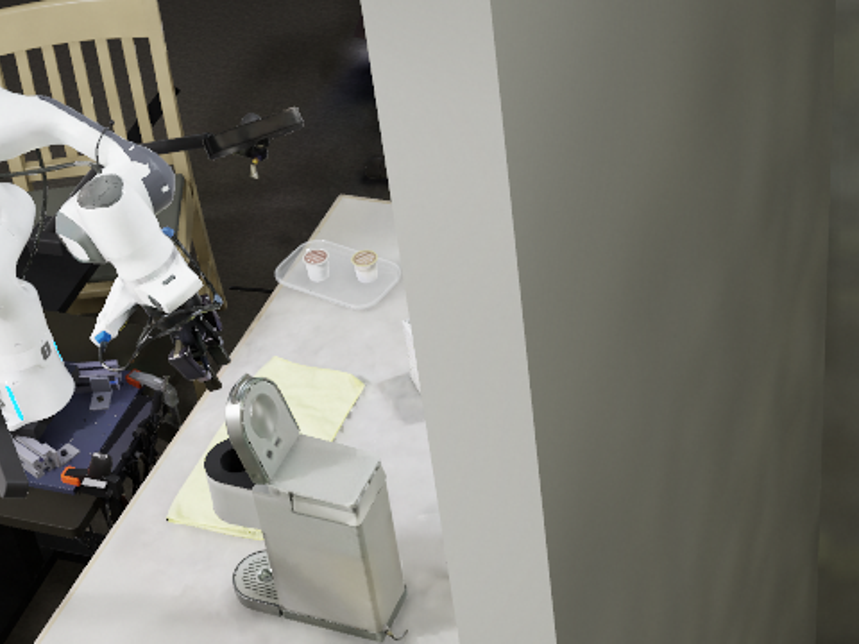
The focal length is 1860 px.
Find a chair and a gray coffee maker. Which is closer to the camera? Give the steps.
Chair: pixel (133, 16), depth: about 414.0 cm
Gray coffee maker: pixel (328, 498), depth: about 258.7 cm
Depths: 258.7 < 414.0
Answer: gray coffee maker
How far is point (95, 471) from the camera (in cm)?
309.6
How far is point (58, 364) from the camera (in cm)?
320.2
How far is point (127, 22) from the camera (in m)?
4.150
